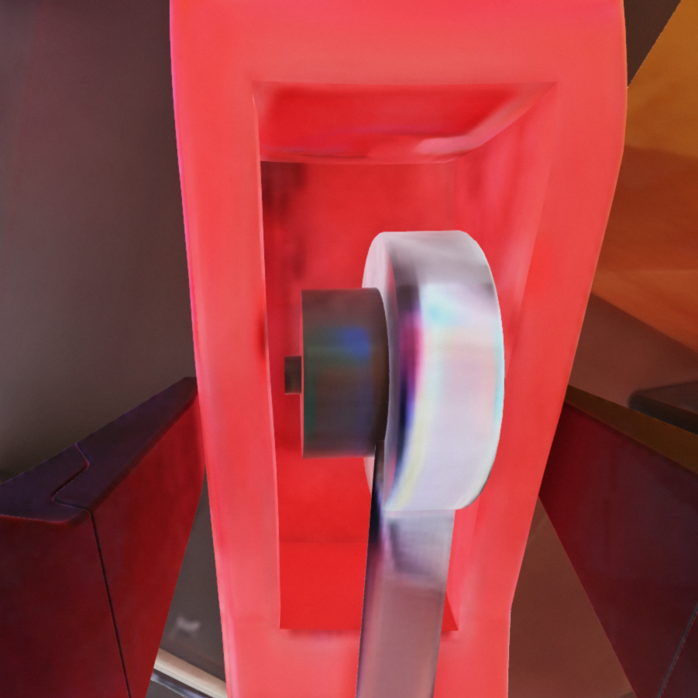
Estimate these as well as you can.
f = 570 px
**please estimate depth for the long thin beige rod at (x=207, y=680)**
0.175 m.

**Give the two-axis move, ignoring depth, that centers the gripper on the long thin beige rod at (x=207, y=680).**
Left: 0.038 m / down: 0.107 m.

